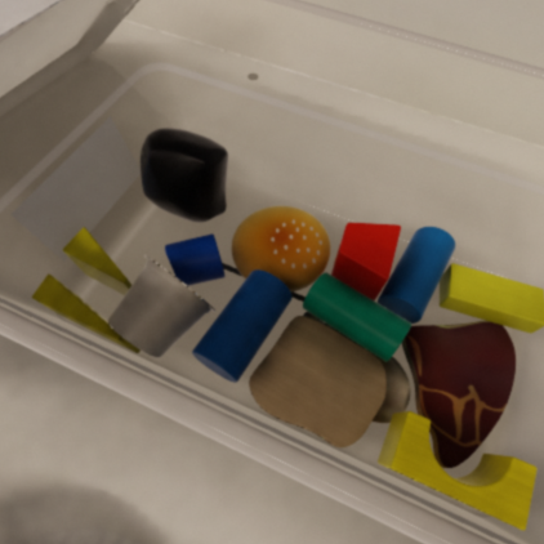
Which is closer to where the photo was taken from, the black block located at (175, 161) or the toy steak located at (468, 397)?
=> toy steak
What's the z-distance of the blue cylinder located at (402, 291) from the camera? In cm, please. Digits only.
=> 20.1
Is the spot at (405, 353) in excess of 14 centimetres from the lens?
=> yes
Could you estimate how far the yellow block located at (500, 495) is from the camera? In cm, please. Digits only.
=> 14.3
